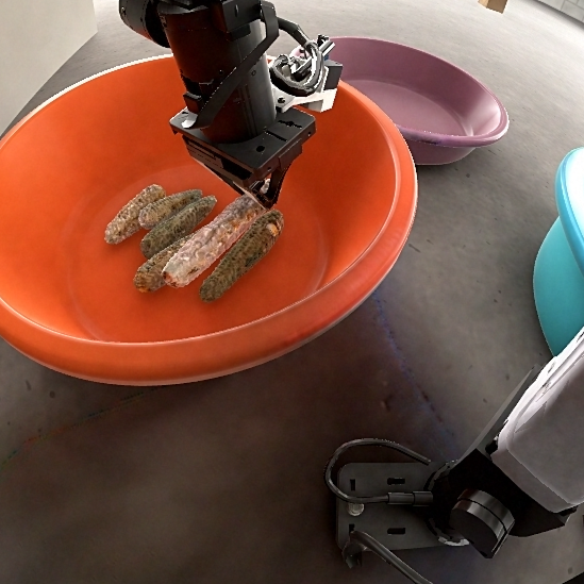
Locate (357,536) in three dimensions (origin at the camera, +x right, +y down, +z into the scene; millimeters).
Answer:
(41, 158, 208)

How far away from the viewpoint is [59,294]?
0.333 meters

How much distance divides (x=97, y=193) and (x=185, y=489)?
0.356 meters

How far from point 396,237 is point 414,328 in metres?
0.151

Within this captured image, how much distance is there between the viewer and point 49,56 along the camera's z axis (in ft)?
1.999

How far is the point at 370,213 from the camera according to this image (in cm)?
31.6

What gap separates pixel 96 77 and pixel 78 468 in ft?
1.355

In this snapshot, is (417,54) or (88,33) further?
(88,33)

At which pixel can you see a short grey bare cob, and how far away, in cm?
(153, 211), 37.1 cm

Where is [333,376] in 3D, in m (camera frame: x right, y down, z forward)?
(0.037, 0.075, 0.334)

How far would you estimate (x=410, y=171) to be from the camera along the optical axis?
11.36 inches

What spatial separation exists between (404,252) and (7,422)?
17.92 inches

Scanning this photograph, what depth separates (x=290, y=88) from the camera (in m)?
0.239

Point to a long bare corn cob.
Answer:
[212,289]

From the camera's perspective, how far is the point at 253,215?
13.22 inches

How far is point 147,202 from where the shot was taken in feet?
1.284

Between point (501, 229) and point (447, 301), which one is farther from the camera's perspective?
point (501, 229)

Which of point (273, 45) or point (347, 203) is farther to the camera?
point (273, 45)

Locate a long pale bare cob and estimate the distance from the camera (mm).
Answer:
(181, 276), 290 mm

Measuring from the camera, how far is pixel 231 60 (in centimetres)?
18.8
